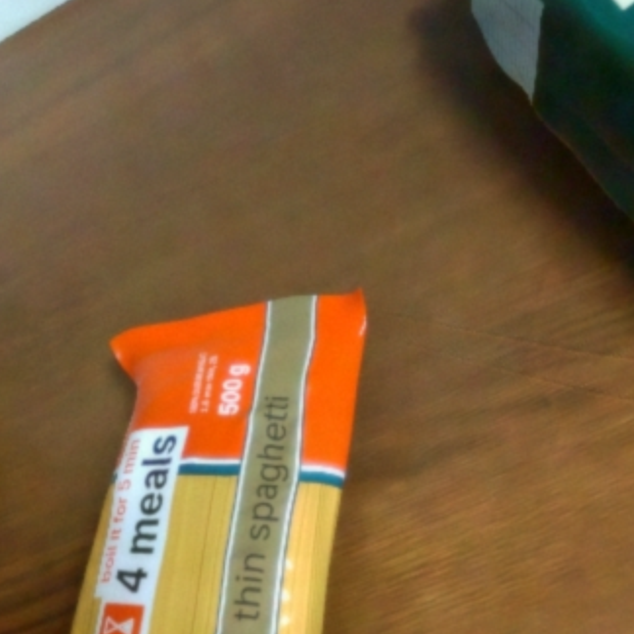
1. how far away is point (x=349, y=263) from the camera in this shot
13.1 in
2. how far away is point (x=67, y=613) from the camera in this shot
10.9 in
3. how far away is point (x=537, y=550) from the camera in this shot
9.7 in
